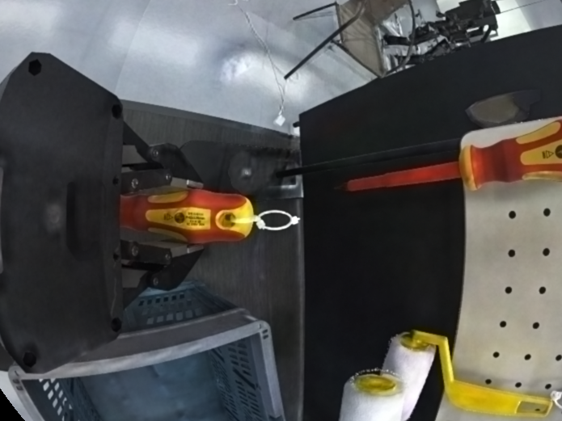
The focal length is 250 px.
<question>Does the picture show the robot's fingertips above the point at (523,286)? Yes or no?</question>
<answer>Yes.</answer>
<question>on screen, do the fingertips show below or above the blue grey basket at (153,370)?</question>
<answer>The fingertips appear above the blue grey basket at (153,370) in the image.</answer>
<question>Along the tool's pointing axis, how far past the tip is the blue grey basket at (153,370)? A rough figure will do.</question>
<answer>The blue grey basket at (153,370) is 7cm ahead.</answer>
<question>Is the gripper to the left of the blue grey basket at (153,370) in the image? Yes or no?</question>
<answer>No</answer>
